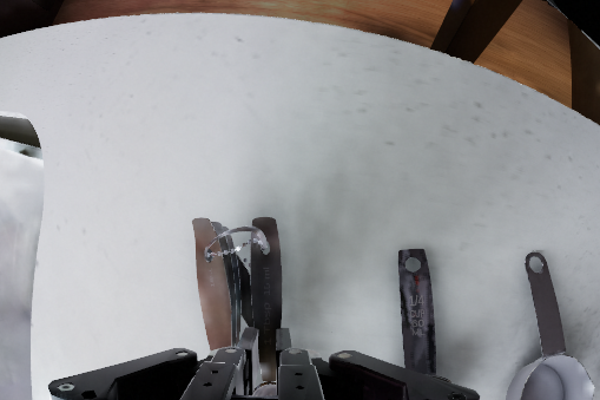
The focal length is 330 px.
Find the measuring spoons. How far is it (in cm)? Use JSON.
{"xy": [243, 297], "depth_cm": 17.3}
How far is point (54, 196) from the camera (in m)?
0.22
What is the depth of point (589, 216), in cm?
15.2
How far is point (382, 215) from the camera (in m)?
0.18
